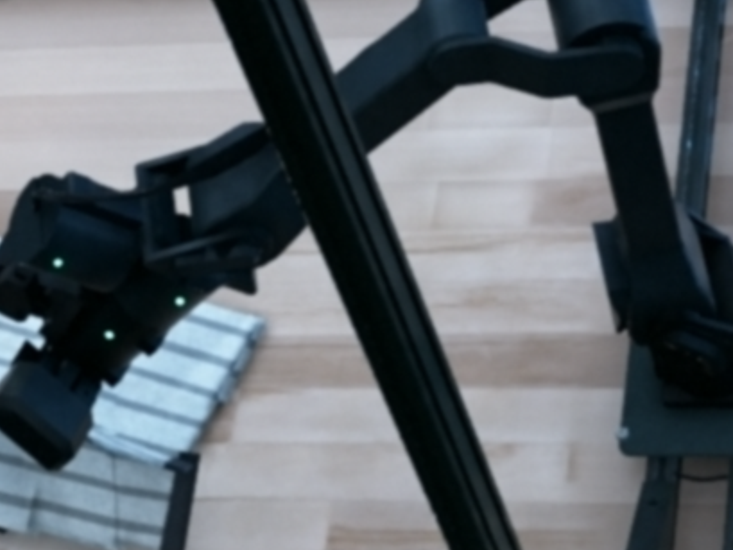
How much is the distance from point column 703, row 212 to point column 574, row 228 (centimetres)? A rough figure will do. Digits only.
9

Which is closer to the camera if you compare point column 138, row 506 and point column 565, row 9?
point column 565, row 9

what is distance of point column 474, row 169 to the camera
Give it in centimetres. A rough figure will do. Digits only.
229

